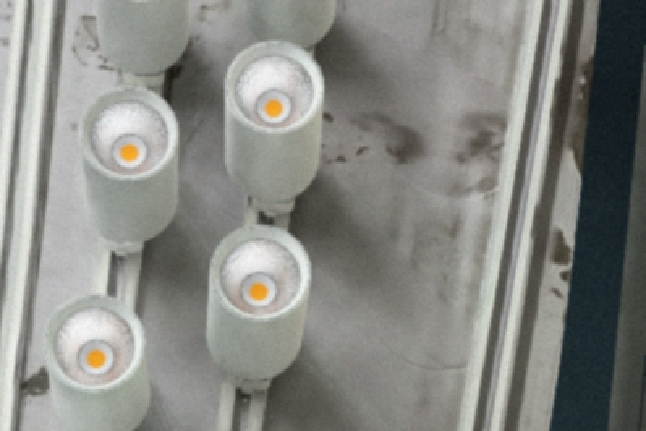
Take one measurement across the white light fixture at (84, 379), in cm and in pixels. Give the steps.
Actual size ≈ 7.7 cm
Endpoints: (50, 386), (147, 367)
Size in pixels = sqrt((147 - 50)^2 + (386 - 367)^2) = 99 px
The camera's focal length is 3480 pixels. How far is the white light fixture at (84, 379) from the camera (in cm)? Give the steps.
Depth = focal length * actual size / size in pixels = 3480 * 7.7 / 99 = 270.7 cm
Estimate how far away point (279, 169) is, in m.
2.726
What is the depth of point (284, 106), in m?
2.703
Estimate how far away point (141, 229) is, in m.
2.760
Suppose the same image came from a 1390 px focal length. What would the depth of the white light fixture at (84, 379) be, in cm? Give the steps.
Depth = focal length * actual size / size in pixels = 1390 * 7.7 / 99 = 108.1 cm
